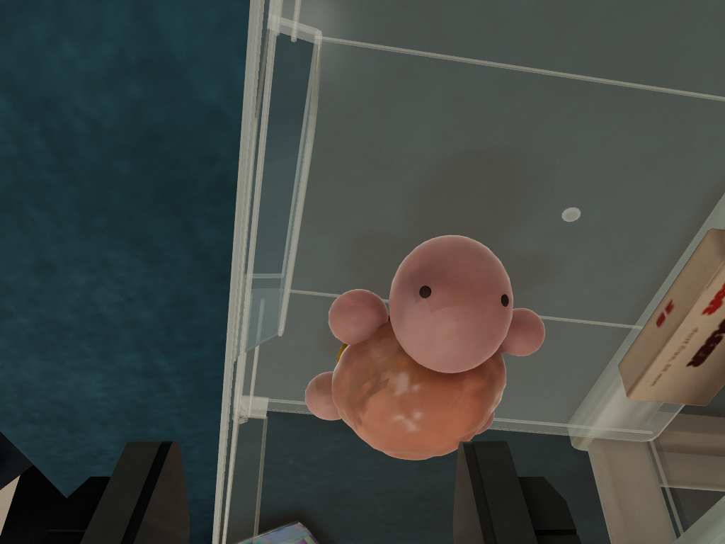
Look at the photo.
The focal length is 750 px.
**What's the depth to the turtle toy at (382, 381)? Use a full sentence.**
The range from the camera to the turtle toy at (382, 381) is 19 centimeters.

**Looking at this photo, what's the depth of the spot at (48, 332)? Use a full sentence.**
The range from the camera to the spot at (48, 332) is 23 centimeters.

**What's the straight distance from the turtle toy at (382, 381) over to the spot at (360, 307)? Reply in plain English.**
Straight-line distance, the turtle toy at (382, 381) to the spot at (360, 307): 2 centimeters.

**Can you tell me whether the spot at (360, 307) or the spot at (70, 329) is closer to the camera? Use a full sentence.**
Of the spot at (360, 307) and the spot at (70, 329), the one in front from the camera's view is the spot at (360, 307).

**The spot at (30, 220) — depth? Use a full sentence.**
The estimated depth of the spot at (30, 220) from the camera is 19 centimeters.

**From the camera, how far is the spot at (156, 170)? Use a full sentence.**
In camera coordinates, the spot at (156, 170) has a depth of 18 centimeters.

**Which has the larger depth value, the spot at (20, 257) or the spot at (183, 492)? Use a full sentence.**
Between the spot at (20, 257) and the spot at (183, 492), the one lying at greater depth is the spot at (20, 257).

